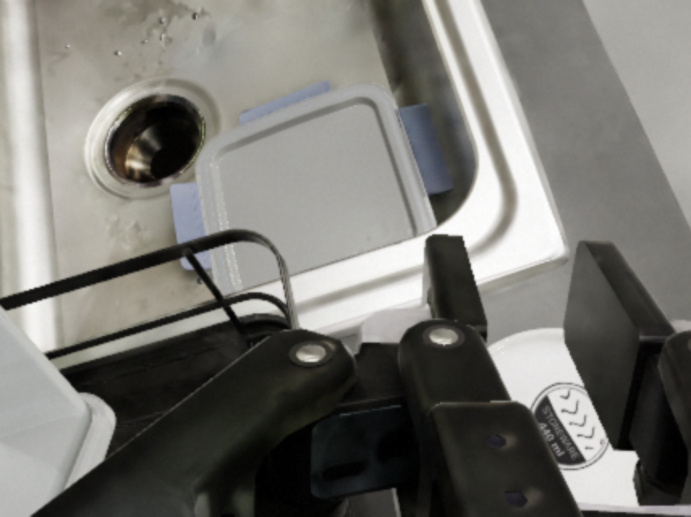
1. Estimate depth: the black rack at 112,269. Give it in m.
0.383 m
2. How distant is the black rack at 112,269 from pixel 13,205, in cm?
37.7 cm
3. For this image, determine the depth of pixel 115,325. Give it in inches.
26.2 in
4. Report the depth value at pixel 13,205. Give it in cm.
71.7 cm
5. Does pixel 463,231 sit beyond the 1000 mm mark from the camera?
nope
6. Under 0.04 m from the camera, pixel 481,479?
nope
